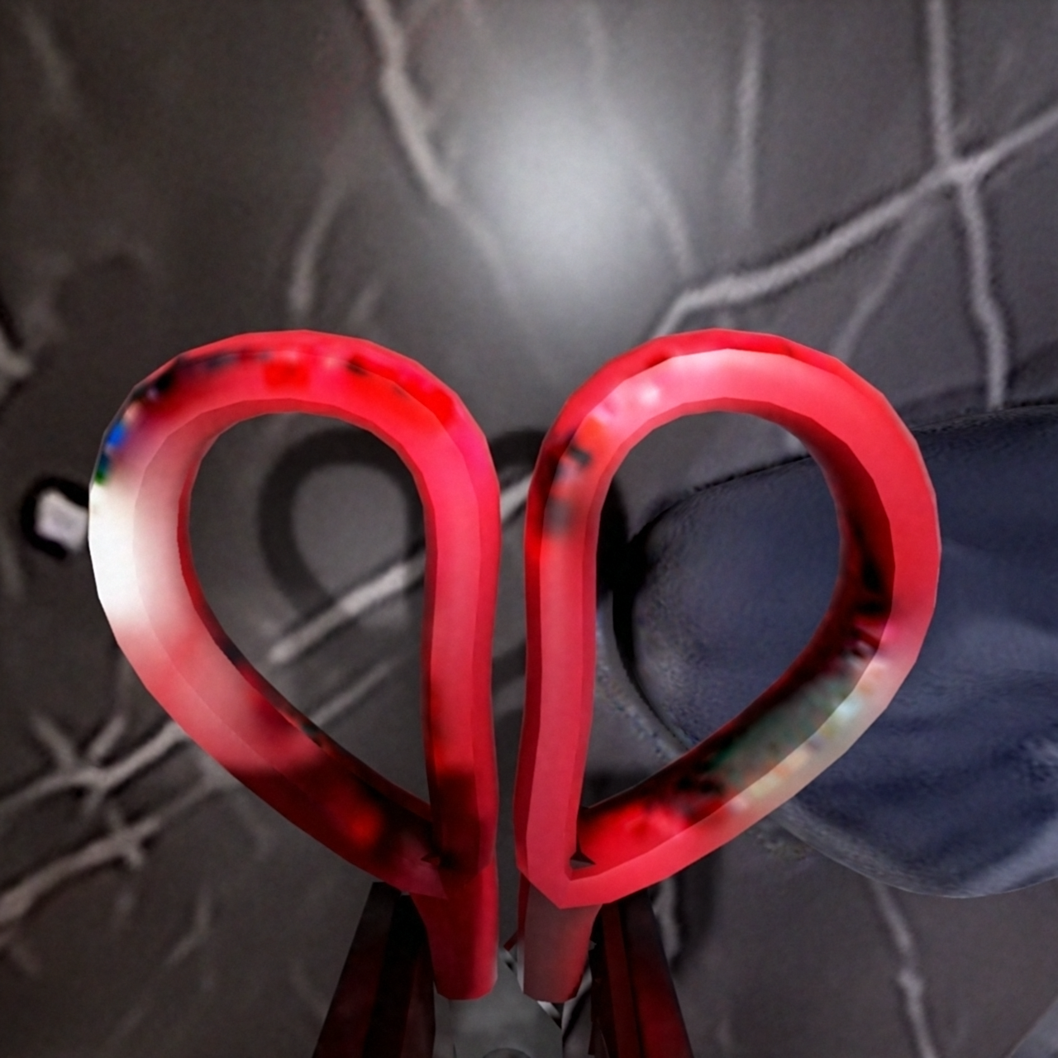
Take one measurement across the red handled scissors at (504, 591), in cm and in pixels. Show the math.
Real size: about 6.0 cm
Opposite edges: (258, 796), (802, 345)
Size in pixels = sqrt((802 - 258)^2 + (796 - 345)^2) = 707 px
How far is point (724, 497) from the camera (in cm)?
13.2
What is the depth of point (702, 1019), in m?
0.176
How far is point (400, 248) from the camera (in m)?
0.124
